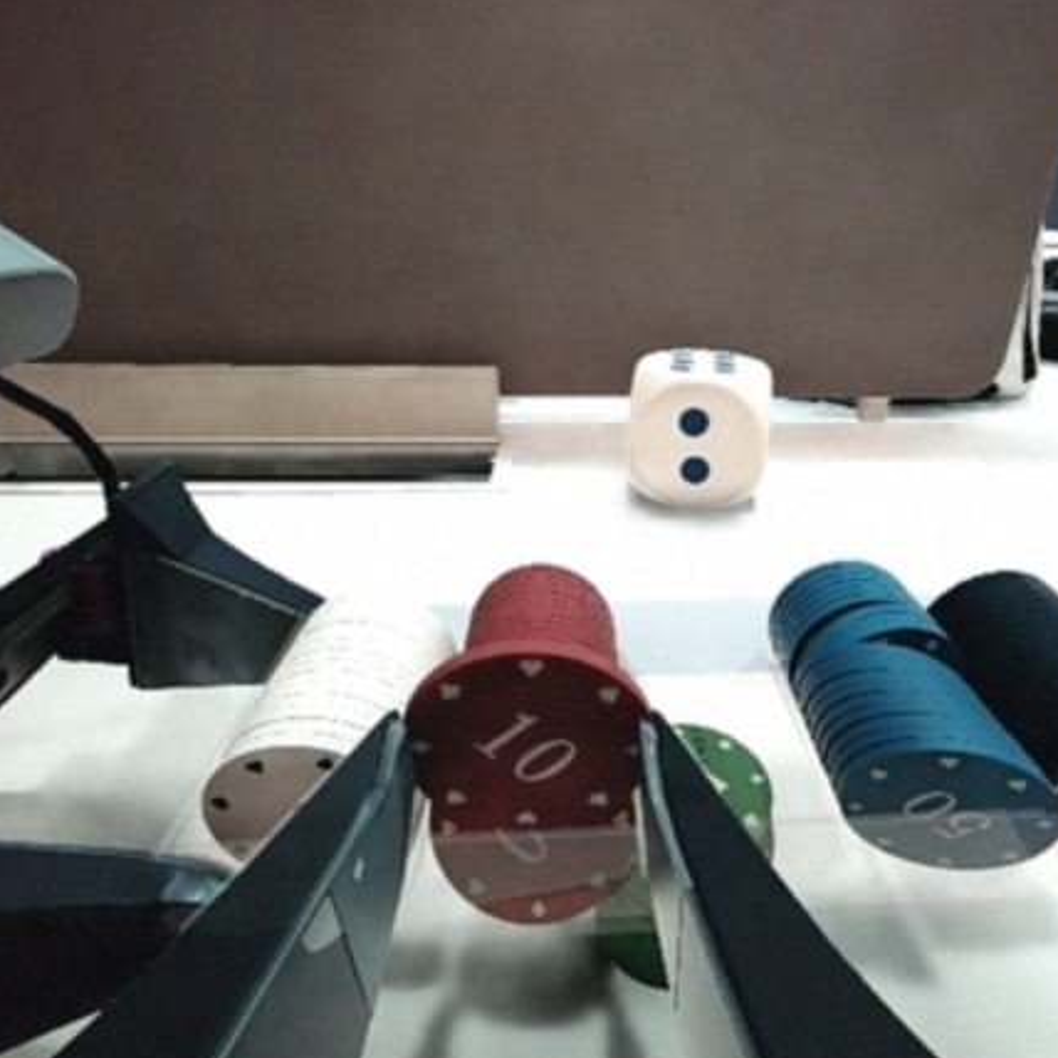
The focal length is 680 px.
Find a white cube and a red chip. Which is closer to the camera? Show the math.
White cube: pixel (683, 463), depth ≈ 39.9 cm
Red chip: pixel (557, 720), depth ≈ 10.0 cm
Compare the depths: 10.0 < 39.9
Answer: red chip
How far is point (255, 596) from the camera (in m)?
0.175
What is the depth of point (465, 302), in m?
0.521
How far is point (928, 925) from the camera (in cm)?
18.1
